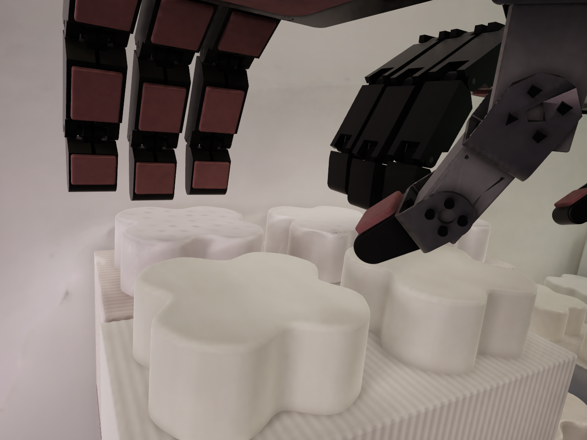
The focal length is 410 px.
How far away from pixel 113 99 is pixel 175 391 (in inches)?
6.00

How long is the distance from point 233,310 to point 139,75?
0.445ft

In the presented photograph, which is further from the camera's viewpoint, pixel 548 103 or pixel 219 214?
pixel 219 214

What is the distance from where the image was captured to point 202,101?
0.245 m

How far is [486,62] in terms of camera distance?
10.25 inches

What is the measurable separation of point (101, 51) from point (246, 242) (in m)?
0.175

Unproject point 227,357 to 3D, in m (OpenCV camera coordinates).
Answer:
(-0.028, 0.058, 0.173)

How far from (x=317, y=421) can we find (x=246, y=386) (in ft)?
0.160

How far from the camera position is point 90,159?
0.765 ft

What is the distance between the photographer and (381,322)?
0.963 ft

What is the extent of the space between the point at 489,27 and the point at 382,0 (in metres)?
0.197

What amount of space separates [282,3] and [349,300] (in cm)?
15.3

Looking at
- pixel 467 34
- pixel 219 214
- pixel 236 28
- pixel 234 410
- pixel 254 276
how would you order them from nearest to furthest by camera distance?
pixel 234 410 < pixel 236 28 < pixel 254 276 < pixel 467 34 < pixel 219 214

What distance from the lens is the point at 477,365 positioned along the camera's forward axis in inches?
10.51

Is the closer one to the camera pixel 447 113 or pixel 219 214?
pixel 447 113

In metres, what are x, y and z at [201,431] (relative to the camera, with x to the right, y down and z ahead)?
(-0.041, 0.093, 0.181)

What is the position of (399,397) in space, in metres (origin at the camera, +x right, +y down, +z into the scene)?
(0.059, 0.099, 0.227)

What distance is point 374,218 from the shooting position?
173mm

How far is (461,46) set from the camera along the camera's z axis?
0.293 m

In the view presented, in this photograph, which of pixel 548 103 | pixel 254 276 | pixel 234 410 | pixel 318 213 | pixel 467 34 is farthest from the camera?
pixel 318 213

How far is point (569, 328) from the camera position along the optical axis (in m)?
0.669

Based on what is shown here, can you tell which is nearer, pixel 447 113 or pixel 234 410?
pixel 234 410

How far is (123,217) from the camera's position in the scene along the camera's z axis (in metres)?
0.359
